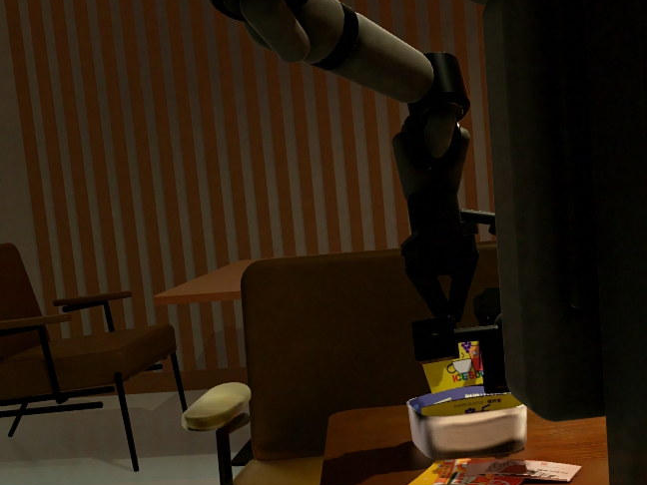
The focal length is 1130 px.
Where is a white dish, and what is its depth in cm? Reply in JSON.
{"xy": [486, 437], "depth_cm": 124.6}
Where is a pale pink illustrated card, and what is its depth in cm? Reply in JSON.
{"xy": [508, 470], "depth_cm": 115.6}
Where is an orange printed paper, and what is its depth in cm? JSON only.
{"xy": [454, 470], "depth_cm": 118.0}
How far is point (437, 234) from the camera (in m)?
1.22
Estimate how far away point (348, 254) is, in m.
2.23
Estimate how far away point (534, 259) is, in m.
0.72
